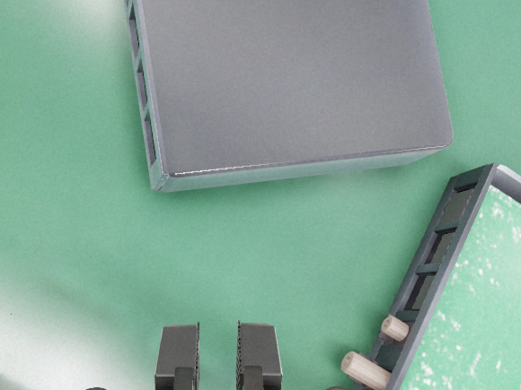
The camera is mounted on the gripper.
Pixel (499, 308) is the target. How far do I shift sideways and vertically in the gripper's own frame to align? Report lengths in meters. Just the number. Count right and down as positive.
(0.104, 0.041)
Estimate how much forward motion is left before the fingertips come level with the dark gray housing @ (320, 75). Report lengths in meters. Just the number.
0.093
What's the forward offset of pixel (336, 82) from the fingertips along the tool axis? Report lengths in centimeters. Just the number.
9.3
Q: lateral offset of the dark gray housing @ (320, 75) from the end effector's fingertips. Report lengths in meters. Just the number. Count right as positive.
0.035
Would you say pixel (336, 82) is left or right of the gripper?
right
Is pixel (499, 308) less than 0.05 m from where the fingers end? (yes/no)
no
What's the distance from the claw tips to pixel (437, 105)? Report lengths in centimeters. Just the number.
12.8
